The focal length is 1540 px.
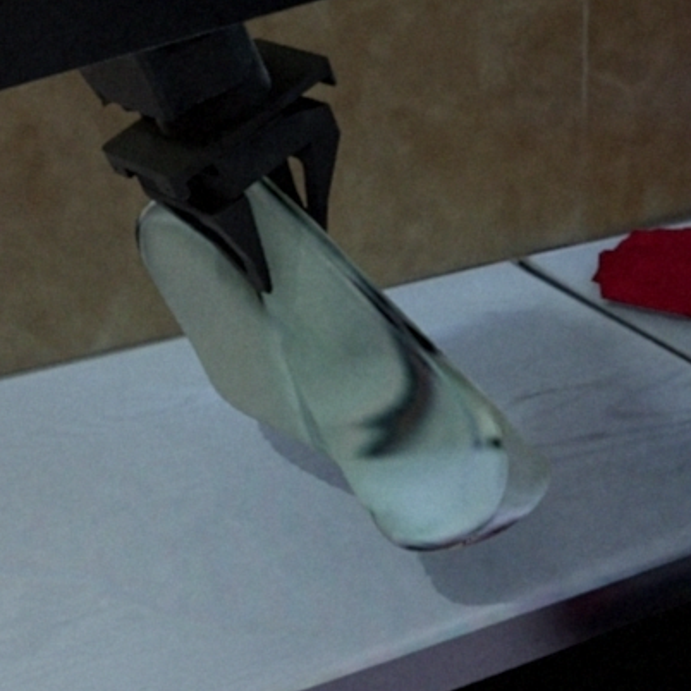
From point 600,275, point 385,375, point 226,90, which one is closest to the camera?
point 226,90

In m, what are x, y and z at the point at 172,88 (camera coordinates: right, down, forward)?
(-0.076, -0.113, 0.693)

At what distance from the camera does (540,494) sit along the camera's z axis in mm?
726

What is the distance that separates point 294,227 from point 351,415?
3.85 inches

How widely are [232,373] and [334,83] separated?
17.0 centimetres

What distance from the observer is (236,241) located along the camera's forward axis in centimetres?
74.2

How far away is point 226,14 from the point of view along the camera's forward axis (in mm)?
361

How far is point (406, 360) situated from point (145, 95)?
6.91 inches

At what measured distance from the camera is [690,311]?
40.23 inches

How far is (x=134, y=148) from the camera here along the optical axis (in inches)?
28.97

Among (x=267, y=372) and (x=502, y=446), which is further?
(x=267, y=372)

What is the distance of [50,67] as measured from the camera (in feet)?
1.241

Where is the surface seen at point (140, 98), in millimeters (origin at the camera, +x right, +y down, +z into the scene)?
(-92, -111, 706)

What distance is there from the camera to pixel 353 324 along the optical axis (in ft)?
2.499

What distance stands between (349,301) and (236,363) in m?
0.093

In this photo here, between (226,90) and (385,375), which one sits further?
(385,375)

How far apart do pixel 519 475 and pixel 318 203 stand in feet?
0.559

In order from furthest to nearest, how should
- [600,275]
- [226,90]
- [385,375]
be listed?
[600,275]
[385,375]
[226,90]

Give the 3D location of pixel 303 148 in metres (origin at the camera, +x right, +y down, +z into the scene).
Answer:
(-0.020, -0.095, 0.753)

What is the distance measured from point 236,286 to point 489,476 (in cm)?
18.6

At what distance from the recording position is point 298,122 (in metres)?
0.740

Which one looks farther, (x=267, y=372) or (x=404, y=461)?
(x=267, y=372)

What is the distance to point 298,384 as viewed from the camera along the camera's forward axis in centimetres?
76.8
